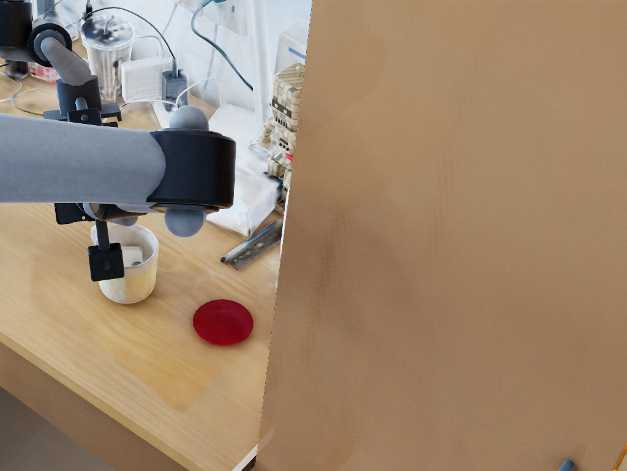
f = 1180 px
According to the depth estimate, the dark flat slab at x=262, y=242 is 177 centimetres from the camera.
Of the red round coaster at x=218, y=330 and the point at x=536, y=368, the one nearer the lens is the point at x=536, y=368.
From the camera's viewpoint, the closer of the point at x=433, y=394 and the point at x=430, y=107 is the point at x=430, y=107.
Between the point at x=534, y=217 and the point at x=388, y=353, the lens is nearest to the point at x=534, y=217.
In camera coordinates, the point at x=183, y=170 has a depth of 102 centimetres.
